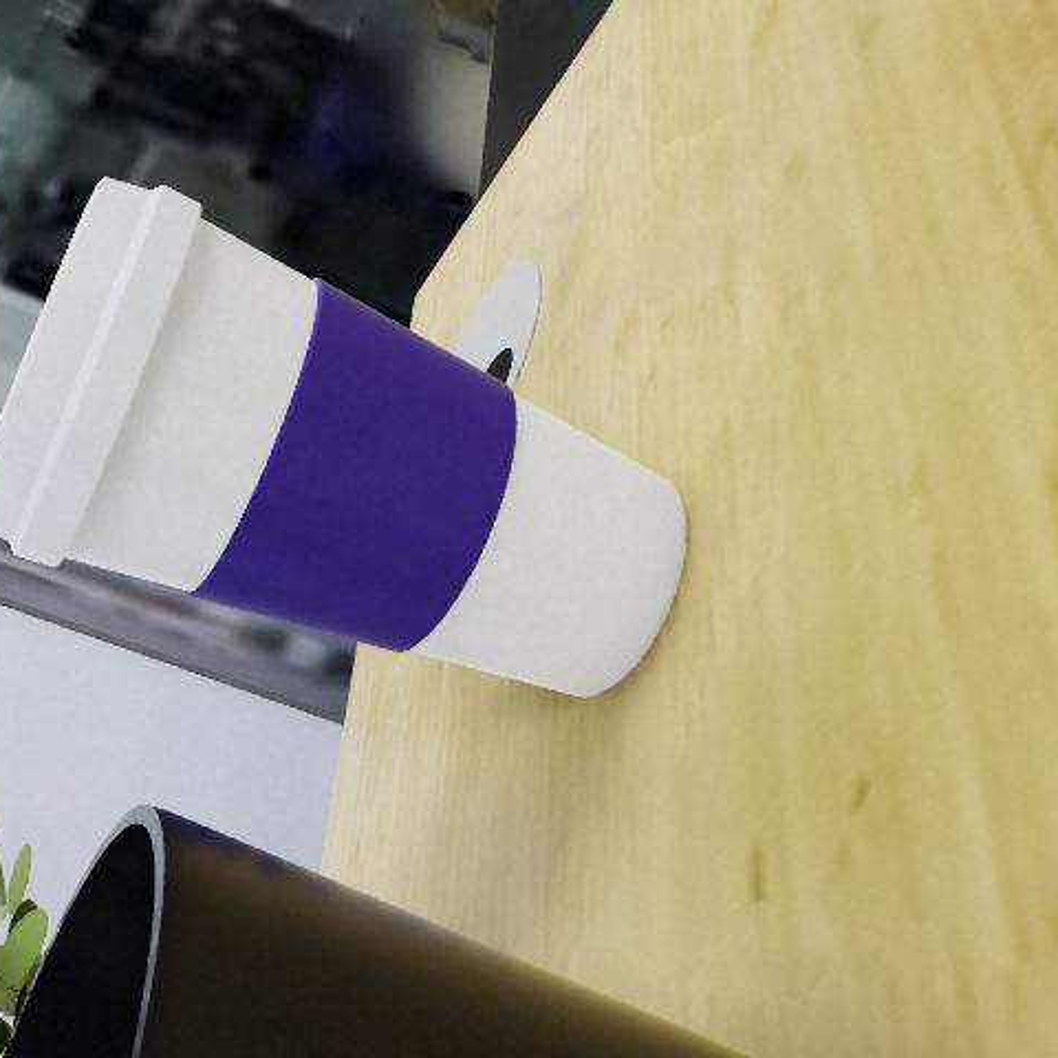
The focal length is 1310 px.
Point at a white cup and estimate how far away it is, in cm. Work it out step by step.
Position in the image: (424, 547)
Endpoints: (344, 638), (458, 357)
Apparent size = sqrt((458 - 344)^2 + (638 - 357)^2) = 303 px
Actual size: about 7.5 cm
Depth = focal length * actual size / apparent size = 1310 * 7.5 / 303 = 32.4 cm
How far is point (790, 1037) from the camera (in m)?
0.233
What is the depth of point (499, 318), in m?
0.552
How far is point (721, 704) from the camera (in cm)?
29.2
